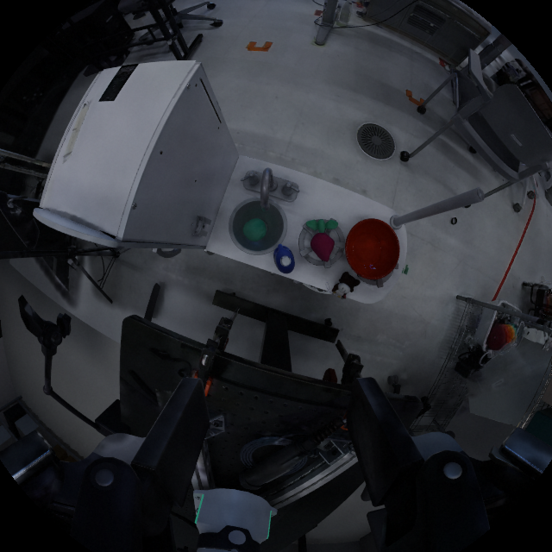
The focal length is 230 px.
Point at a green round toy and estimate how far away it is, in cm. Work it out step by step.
Position in the image: (252, 231)
Endpoints: (244, 235), (265, 224)
Span in the image = √((265 − 244)² + (235 − 224)²) = 24 px
Physical span ≈ 6.9 cm
Distance from the camera = focal length × physical span ÷ span in the image = 230 × 6.9 ÷ 24 = 66.1 cm
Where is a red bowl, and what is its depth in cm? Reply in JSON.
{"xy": [378, 253], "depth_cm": 59.9}
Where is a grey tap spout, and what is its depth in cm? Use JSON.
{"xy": [268, 180], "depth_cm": 45.5}
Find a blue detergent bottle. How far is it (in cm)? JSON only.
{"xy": [279, 254], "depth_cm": 53.3}
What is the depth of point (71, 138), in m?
0.238
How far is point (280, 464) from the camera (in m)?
0.299
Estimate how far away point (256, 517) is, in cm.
25.8
